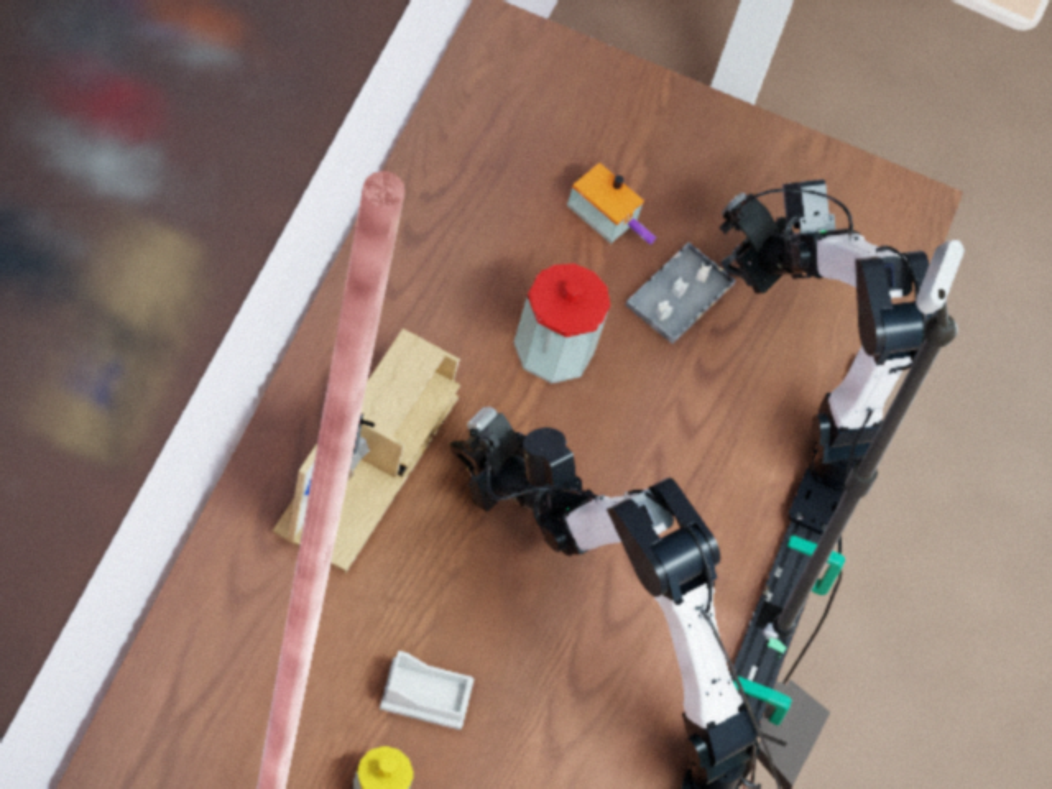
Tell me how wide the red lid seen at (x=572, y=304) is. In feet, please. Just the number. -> 0.4
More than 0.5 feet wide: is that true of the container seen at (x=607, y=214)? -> No.
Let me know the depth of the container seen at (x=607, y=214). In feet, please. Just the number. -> 13.0
